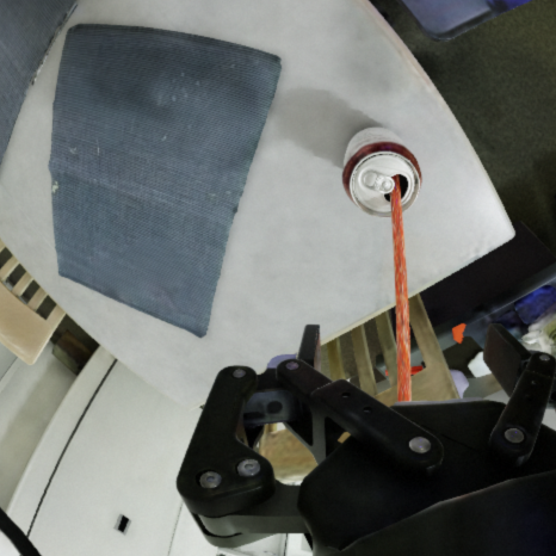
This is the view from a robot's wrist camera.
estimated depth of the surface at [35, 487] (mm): 1040
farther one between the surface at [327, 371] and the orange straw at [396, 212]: surface at [327, 371]
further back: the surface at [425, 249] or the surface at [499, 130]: surface at [499, 130]
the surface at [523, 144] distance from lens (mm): 837
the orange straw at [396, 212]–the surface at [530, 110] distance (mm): 1071
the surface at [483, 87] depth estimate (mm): 781
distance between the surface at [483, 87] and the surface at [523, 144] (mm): 257
